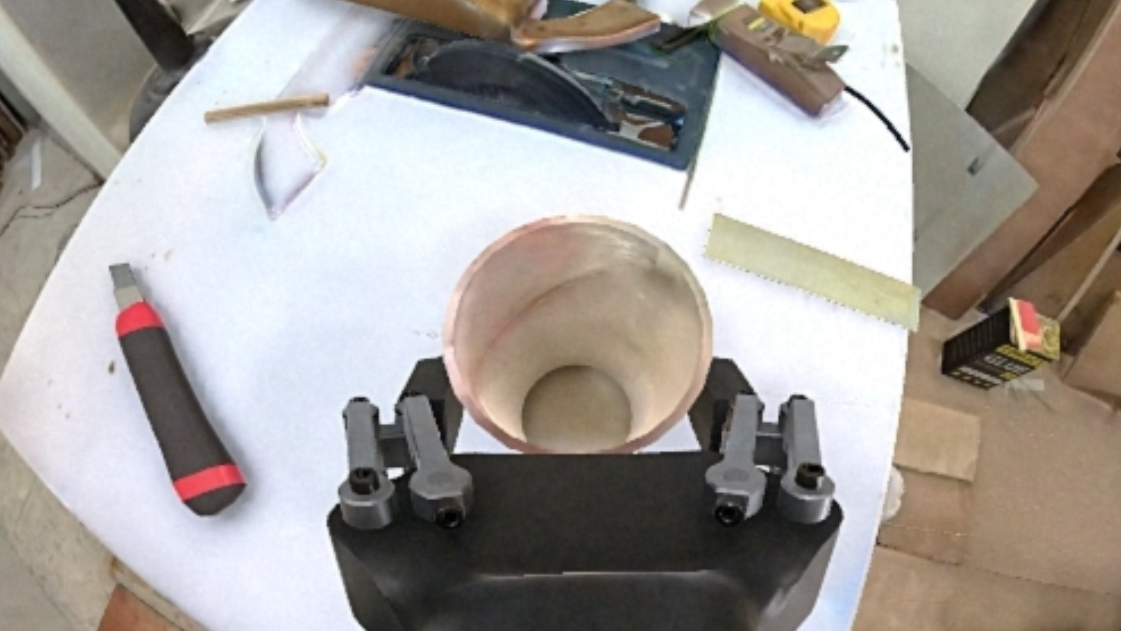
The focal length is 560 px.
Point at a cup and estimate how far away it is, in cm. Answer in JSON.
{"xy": [525, 321], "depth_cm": 21.0}
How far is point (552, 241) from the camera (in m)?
0.177
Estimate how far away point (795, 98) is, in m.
0.376
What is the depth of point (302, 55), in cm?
40.8
